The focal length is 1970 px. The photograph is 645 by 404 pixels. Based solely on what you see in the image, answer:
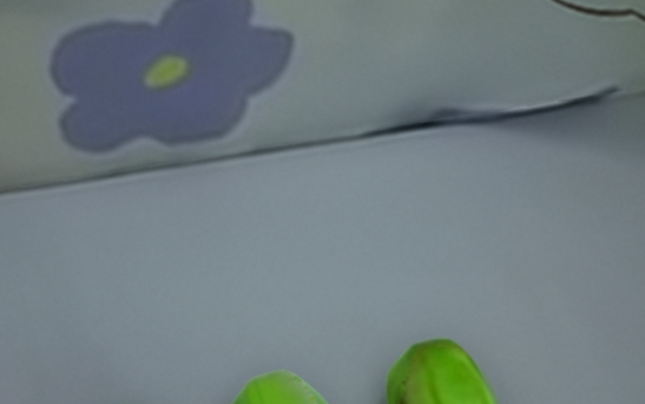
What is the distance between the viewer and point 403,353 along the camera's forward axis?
2.845 ft

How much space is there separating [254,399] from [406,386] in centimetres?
6.8

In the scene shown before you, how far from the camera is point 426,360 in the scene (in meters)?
0.85

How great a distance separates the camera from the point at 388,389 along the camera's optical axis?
34.00 inches

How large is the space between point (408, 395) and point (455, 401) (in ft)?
0.07

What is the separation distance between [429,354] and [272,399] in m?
0.07

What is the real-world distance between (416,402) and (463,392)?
0.02m

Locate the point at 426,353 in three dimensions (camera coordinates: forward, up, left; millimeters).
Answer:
(857, -66, -45)

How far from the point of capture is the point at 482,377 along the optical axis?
855 mm

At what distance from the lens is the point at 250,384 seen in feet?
2.76

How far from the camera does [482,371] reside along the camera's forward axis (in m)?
0.87

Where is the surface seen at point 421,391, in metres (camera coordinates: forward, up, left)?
(0.845, -0.081, -0.042)

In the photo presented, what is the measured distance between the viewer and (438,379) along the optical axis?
84.6 centimetres

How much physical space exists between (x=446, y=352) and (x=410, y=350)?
16 mm

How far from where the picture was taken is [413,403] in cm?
84.7

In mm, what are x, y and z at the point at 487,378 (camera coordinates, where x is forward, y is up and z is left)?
(868, -77, -73)

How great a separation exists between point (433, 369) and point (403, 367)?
15 millimetres

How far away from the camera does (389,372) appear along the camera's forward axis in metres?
0.87
